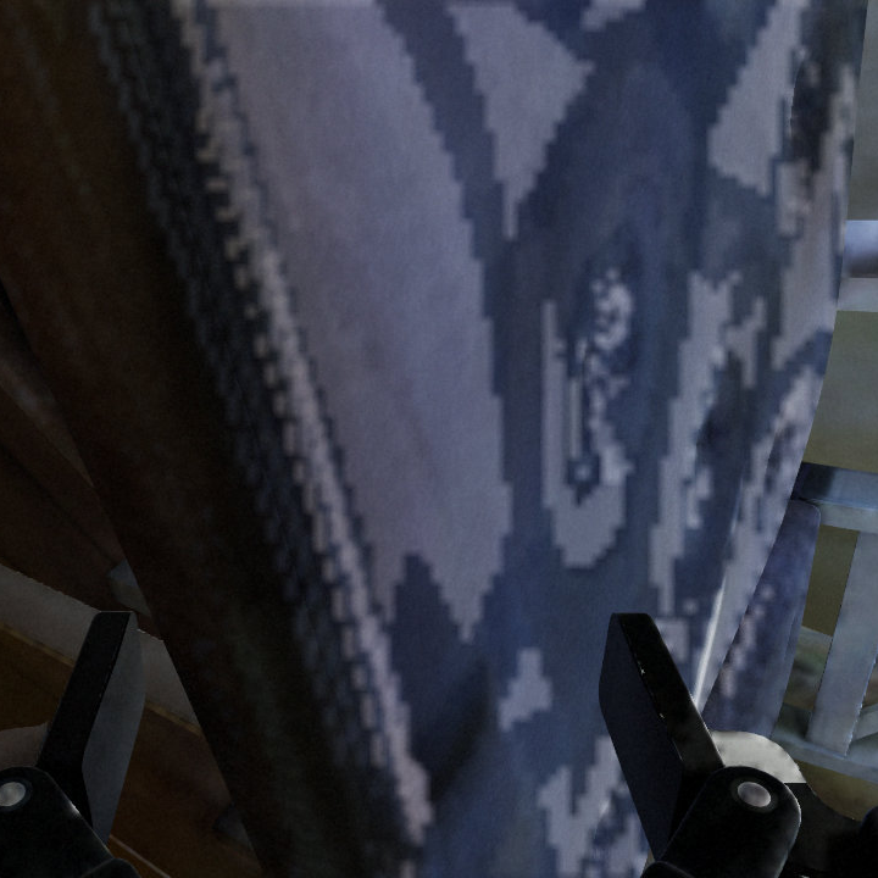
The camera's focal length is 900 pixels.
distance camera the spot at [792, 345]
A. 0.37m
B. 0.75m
A
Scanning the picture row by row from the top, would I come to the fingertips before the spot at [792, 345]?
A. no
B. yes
A
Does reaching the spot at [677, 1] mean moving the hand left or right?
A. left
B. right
B
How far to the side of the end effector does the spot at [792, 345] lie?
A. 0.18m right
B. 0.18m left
A
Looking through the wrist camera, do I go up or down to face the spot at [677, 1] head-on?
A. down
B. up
B
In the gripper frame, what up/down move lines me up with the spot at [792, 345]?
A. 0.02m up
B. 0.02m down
B
